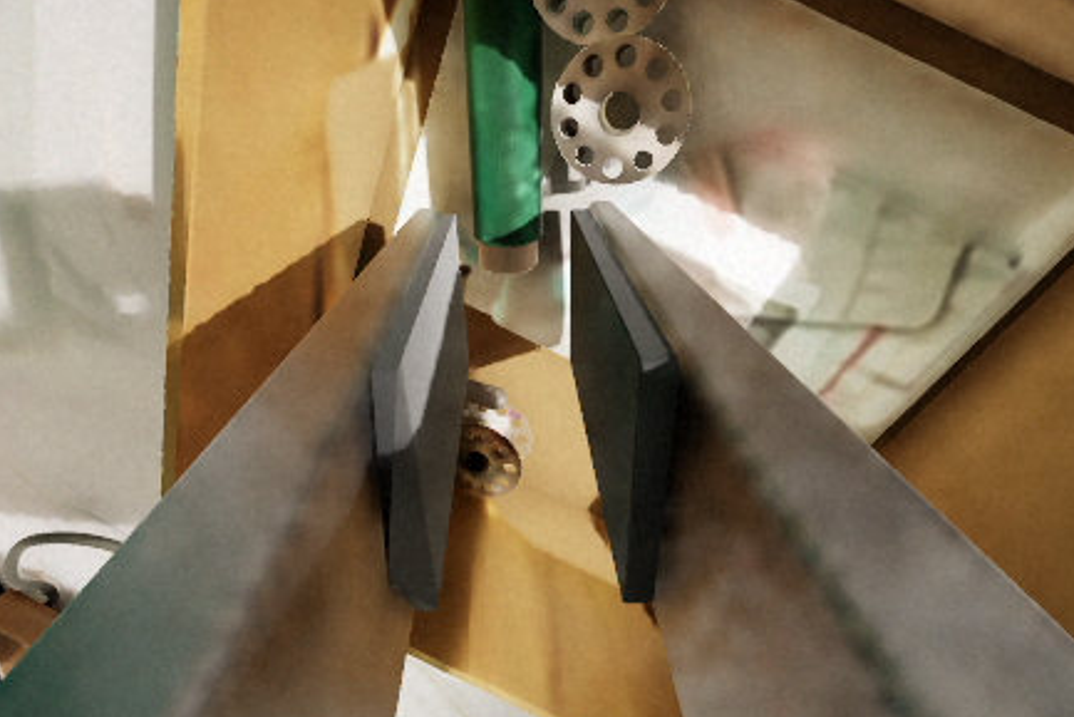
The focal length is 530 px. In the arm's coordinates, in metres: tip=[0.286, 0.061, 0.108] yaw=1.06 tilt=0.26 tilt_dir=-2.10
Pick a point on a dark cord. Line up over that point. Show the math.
Dark cord: pixel (16, 581)
Going straight down, the gripper lands at: (534, 265)
Error right in the picture ~ -0.205 m
Error up in the picture ~ -0.131 m
Picture right, in the arm's axes = (cos(yaw), sin(yaw)) = (cos(1.06), sin(1.06)) = (0.489, 0.872)
Picture up, in the arm's axes = (-sin(yaw), cos(yaw)) = (-0.872, 0.489)
Move = error right * picture right + error up * picture up = -0.205 * (0.489, 0.872) + (-0.131) * (-0.872, 0.489) = (0.014, -0.243) m
New position = tip + move = (0.286, 0.061) + (0.014, -0.243) = (0.300, -0.182) m
Distance to move = sqrt(0.014**2 + (-0.243)**2) = 0.243 m
Lined up before the move (within 0.02 m)? 0.243 >= 0.02, so no
